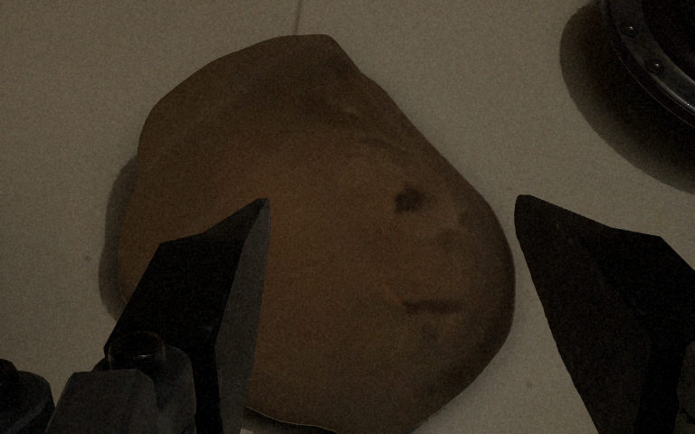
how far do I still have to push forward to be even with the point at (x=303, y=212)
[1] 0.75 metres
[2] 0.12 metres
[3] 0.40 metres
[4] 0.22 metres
4
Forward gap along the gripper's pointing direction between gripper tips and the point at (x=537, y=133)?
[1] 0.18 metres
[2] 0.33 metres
2
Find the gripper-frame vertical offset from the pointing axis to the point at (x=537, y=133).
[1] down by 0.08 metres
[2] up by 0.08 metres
1
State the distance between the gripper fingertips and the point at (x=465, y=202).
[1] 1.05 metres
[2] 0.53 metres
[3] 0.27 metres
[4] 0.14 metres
3
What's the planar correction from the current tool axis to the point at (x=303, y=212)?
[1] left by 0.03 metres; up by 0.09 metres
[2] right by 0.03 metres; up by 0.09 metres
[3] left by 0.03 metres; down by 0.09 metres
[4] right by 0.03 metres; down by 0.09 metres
3
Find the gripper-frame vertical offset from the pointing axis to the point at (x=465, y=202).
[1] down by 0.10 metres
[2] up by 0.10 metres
1
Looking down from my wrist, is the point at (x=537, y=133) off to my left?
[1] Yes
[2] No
2
